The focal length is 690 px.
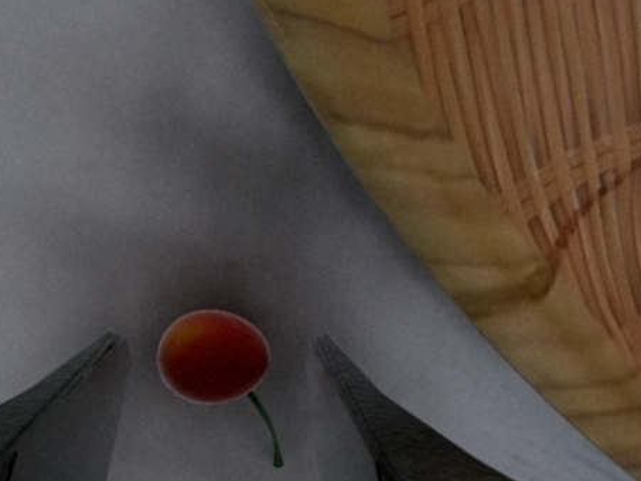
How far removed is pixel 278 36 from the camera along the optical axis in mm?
97

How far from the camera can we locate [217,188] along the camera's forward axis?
14.5 centimetres

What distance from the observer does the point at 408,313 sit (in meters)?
0.162

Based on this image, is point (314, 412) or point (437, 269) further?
point (314, 412)

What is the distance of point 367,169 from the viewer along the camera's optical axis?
11.0 cm

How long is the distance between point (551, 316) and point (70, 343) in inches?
4.15

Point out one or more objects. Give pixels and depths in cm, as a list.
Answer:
- red cherry [194, 345]: 13.8 cm

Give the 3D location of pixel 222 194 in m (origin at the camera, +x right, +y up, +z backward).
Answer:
(-0.021, 0.010, -0.145)

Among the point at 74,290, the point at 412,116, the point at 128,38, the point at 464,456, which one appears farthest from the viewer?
the point at 74,290

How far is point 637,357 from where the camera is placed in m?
0.130

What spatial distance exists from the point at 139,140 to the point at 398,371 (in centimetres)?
8.2

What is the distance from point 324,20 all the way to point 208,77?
0.044 meters

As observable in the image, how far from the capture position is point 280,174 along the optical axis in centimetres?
14.5

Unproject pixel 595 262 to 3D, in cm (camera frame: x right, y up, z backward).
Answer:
(5.0, -0.4, -13.0)

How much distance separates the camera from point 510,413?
177mm

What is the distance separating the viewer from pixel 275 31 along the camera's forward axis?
9.7cm

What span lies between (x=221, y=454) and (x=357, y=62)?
0.377 feet

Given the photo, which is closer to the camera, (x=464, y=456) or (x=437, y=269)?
(x=464, y=456)
